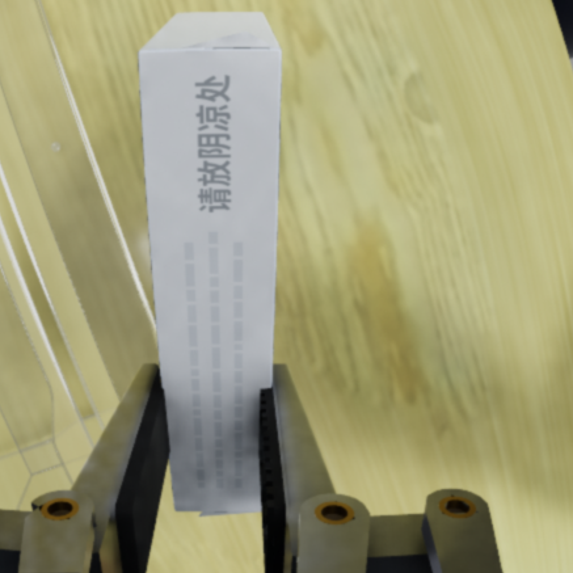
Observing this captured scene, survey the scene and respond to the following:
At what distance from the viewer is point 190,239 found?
0.126 m

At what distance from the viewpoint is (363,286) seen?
1.238ft

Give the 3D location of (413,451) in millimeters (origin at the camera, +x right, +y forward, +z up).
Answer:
(85, 400, -107)

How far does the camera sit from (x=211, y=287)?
0.433 ft

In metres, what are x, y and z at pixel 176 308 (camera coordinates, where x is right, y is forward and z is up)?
(-0.024, 0.134, -0.005)

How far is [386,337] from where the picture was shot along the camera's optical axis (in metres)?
0.385

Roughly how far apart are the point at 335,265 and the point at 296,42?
13.3 centimetres

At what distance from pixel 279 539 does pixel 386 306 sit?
29.0cm

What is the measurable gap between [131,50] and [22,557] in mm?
313

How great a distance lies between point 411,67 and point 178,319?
0.940 ft

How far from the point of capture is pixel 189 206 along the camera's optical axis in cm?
12.3

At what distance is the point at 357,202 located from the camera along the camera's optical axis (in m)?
0.369

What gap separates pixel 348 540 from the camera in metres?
0.083

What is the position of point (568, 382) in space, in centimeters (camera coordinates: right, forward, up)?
(20.2, 41.8, -6.5)

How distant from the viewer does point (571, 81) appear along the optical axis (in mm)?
387

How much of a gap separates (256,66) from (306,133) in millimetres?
253

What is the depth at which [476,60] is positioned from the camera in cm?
37.2

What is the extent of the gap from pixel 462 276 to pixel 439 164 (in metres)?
0.071
